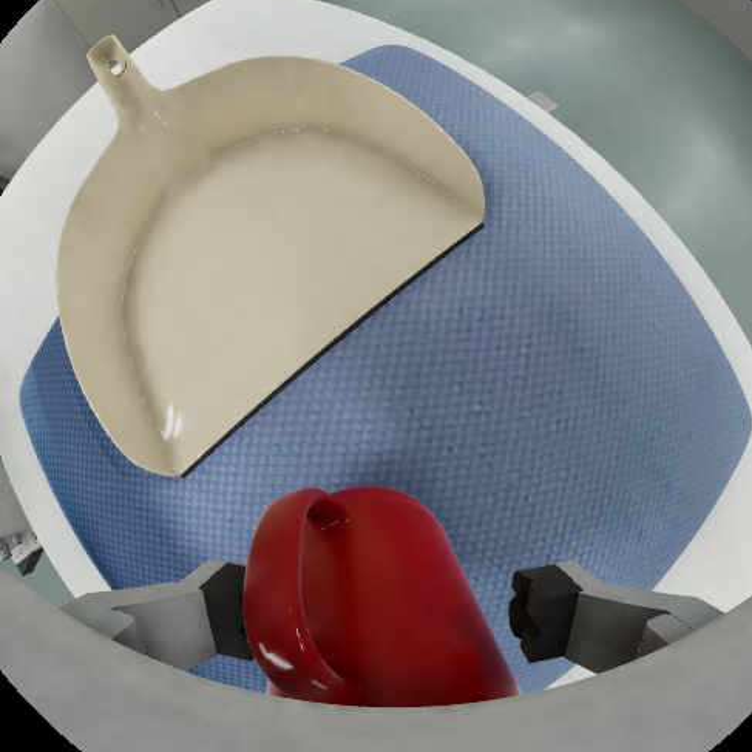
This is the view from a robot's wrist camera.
The beige dustpan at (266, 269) is located 6.2 inches from the end effector's fingertips.
From the end effector fingertips to point (88, 206) it is 9.1 inches.
According to the wrist camera, point (101, 351) sits relative to the claw's center line at 2.8 inches up.
Counting only the direction the gripper points, point (101, 351) is ahead of the jaw tips by 2.7 inches.
Distance from the fingertips to point (715, 484): 9.4 inches.
Lining my fingers up with point (101, 351) takes a sideways move of 6.4 inches to the left.
